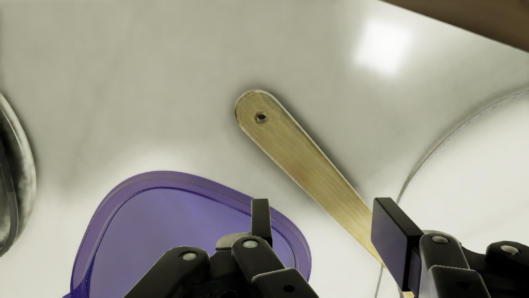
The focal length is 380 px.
Moving straight along its axis, the tool tip reaches the level of pixel [345, 201] after 86 millimeters.
Ignoring sideways offset, pixel [10, 124] is ahead of the fingertips along the gripper's pointing direction by 94 millimeters.
Measured against the claw, pixel [275, 147] lies left.
The left/right displacement of pixel [10, 124] relative to the tool tip is 185 millimeters left.
